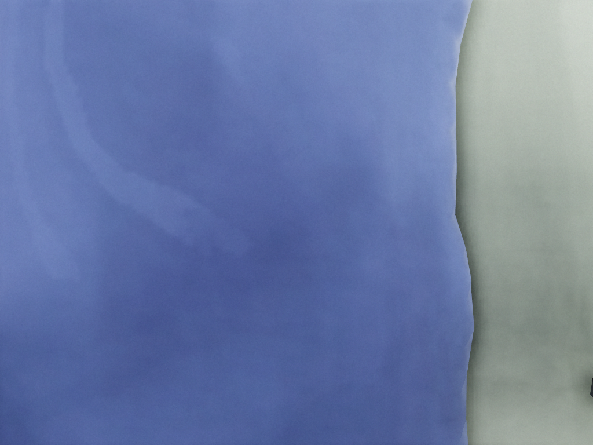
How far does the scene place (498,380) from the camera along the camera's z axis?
0.261 ft

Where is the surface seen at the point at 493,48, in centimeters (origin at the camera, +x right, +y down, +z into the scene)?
(2.6, -2.3, 8.5)

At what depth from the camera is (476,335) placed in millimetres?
81

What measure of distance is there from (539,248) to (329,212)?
0.038 meters

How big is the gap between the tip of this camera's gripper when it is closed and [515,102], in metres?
0.041

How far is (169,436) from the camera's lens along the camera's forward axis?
5.3cm

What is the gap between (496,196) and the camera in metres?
0.082

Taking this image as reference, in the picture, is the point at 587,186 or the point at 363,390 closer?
the point at 363,390

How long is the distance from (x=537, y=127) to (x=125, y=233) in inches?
2.15

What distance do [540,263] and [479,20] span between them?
1.28 inches

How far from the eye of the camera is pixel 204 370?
0.053 meters

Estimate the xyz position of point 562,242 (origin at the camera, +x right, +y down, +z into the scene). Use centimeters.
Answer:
(3.3, 0.2, 8.1)

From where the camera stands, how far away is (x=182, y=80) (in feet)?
0.181

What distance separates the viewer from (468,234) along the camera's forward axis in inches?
3.24

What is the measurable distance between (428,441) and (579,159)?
0.044m

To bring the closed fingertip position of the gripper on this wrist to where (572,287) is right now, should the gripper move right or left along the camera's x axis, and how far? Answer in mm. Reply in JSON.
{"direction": "right", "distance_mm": 33}

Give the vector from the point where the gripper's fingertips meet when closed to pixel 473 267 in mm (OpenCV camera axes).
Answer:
(22, -6, 11)

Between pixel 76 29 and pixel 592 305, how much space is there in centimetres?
6.5

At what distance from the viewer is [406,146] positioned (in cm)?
5.9

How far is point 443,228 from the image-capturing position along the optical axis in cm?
6.0

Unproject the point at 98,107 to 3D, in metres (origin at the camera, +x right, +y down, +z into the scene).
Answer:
(-0.016, -0.010, 0.054)

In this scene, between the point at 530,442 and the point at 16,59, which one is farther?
the point at 530,442

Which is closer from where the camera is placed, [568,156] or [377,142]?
[377,142]
